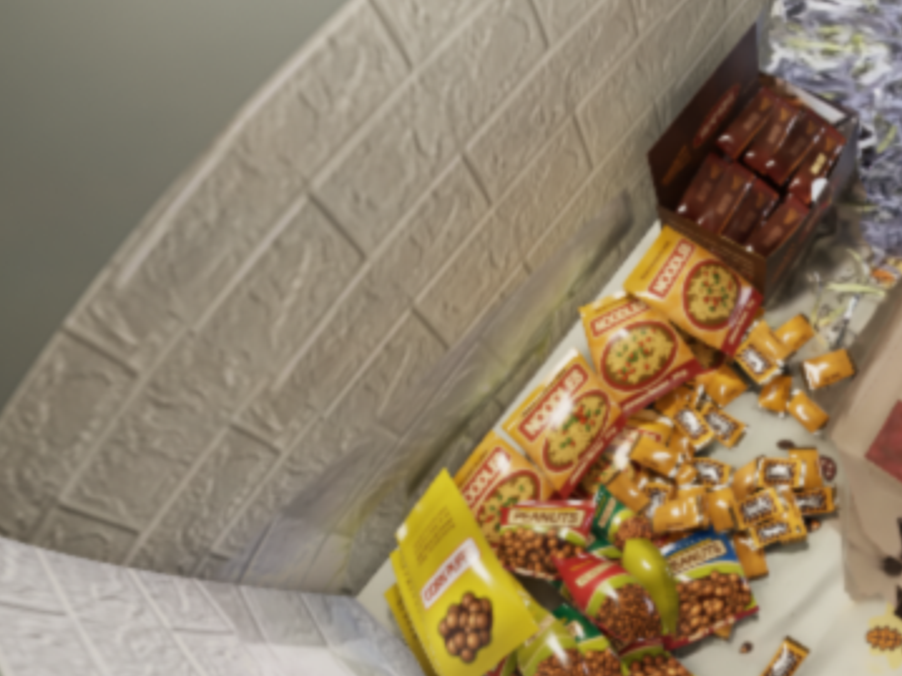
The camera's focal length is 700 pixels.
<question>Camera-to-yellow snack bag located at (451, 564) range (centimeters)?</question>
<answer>Roughly 57.0 centimetres</answer>
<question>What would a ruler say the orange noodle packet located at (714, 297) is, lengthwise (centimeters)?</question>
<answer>Roughly 12.5 centimetres</answer>
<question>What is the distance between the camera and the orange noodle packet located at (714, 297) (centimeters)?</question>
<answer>Roughly 65.2 centimetres</answer>
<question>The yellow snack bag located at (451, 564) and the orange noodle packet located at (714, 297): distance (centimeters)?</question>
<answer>Roughly 34.9 centimetres</answer>
